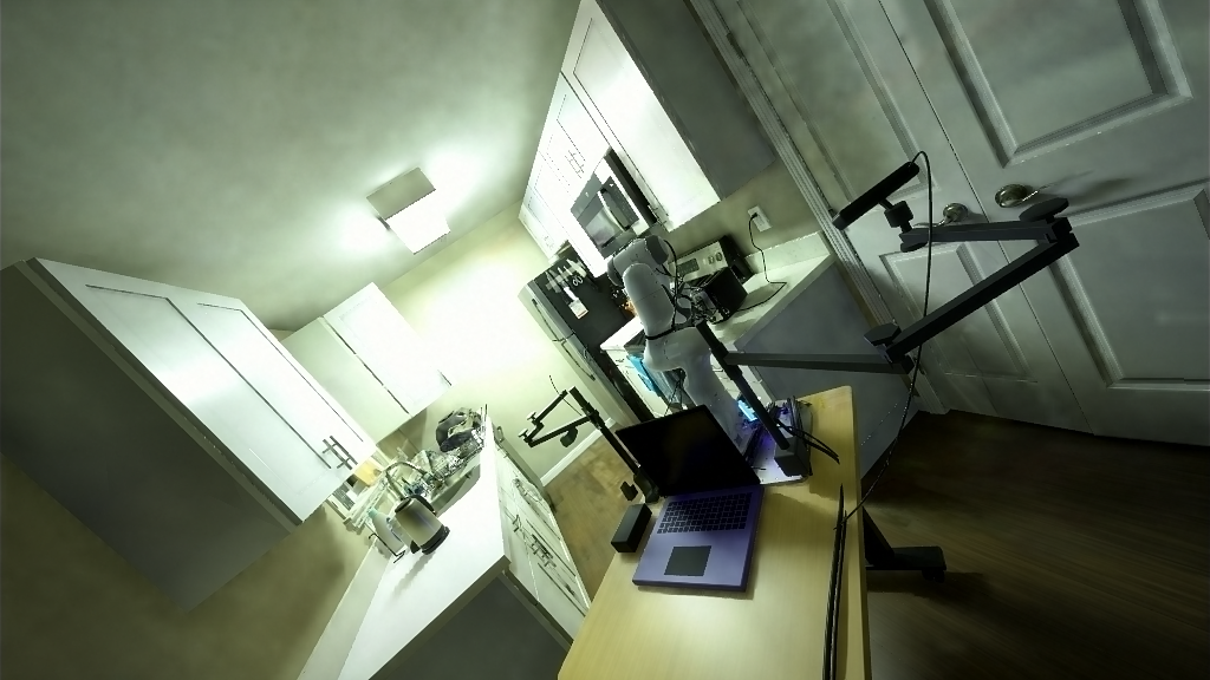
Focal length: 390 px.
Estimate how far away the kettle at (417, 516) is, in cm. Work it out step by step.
Physical span ≈ 24.7 cm
Edge pixels: (404, 500), (440, 545)
Span in pixels = sqrt((440 - 404)^2 + (545 - 500)^2) = 58 px
Distance from the camera = focal length * physical span / span in pixels = 390 * 24.7 / 58 = 166.1 cm
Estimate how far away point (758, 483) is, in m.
1.02
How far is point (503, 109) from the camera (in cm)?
208.4
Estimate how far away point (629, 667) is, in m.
0.84
